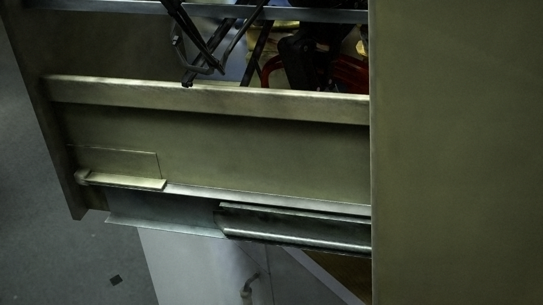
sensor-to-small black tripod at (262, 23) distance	29.6 inches
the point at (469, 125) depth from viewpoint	21.0 inches
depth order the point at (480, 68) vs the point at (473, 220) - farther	The point at (473, 220)
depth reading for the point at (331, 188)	25.6 inches
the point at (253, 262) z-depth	43.3 inches
